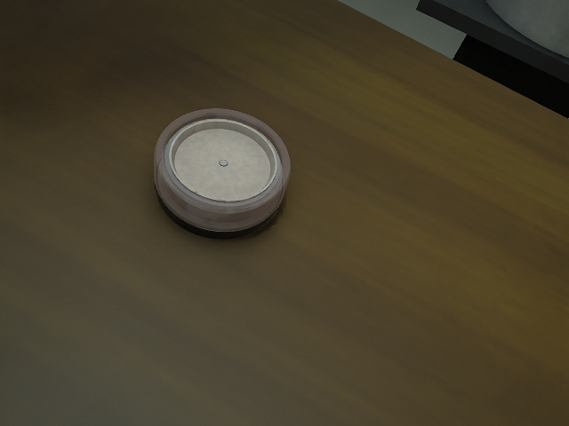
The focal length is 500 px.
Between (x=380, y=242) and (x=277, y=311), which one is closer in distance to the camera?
(x=277, y=311)

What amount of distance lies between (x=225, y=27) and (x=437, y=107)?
139mm

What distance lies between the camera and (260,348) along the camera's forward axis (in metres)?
0.191

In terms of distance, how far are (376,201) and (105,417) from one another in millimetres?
153

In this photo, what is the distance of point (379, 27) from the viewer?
341mm

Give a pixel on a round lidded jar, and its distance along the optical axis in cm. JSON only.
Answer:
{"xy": [200, 159], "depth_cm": 21.6}

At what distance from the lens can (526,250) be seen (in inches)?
9.78

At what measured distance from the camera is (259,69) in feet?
0.944

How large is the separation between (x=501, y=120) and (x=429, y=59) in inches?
2.47

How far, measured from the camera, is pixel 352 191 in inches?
9.75

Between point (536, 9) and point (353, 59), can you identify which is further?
point (536, 9)

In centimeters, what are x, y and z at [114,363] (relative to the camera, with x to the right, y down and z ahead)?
(-6.0, 5.4, 17.6)

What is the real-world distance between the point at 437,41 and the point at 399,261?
171.3 centimetres

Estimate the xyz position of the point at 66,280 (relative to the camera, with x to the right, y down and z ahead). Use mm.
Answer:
(-84, 26, 190)

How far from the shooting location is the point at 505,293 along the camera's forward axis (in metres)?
0.230

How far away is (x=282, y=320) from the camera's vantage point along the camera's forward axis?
0.653 feet

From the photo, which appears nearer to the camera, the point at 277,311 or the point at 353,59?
the point at 277,311

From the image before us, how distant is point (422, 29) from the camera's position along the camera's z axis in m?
1.771
